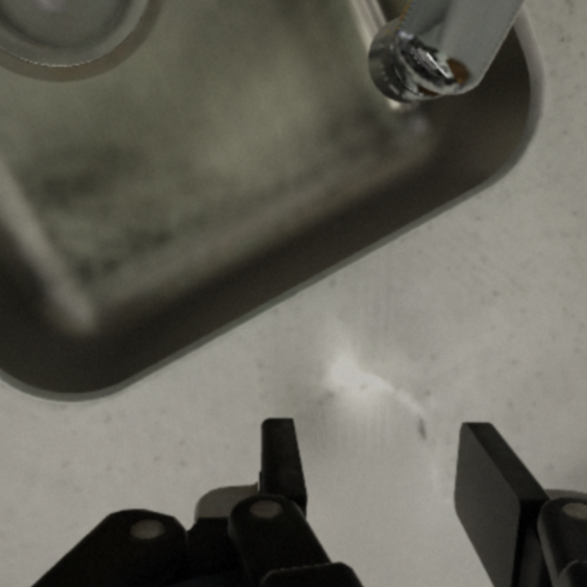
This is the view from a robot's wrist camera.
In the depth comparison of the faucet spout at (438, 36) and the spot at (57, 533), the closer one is the faucet spout at (438, 36).
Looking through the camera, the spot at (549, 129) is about 346 millimetres away.
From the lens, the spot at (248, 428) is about 341 millimetres away.
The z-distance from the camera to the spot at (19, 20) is 468 millimetres.
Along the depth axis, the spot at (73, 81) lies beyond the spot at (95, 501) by 112 millimetres.
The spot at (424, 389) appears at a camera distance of 356 millimetres.
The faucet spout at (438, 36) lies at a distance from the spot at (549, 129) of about 188 millimetres.
